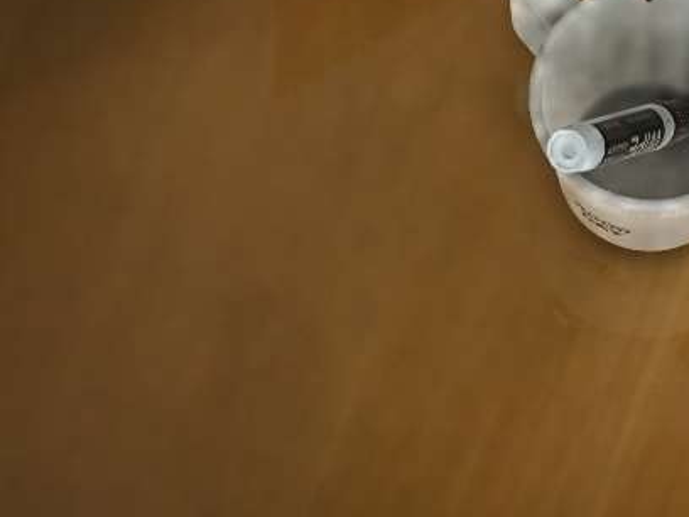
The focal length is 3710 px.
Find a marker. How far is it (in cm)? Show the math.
Position in the image: (563, 149)
Opposite edges: (604, 116), (617, 161)
Size in pixels = √((617 − 604)² + (161 − 116)²) = 47 px
Physical size ≈ 1.8 cm
Distance = focal length × physical size / size in pixels = 3710 × 1.8 / 47 = 142.1 cm
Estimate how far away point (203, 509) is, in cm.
148.1
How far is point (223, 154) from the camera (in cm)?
152.7
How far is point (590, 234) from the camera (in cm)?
151.4
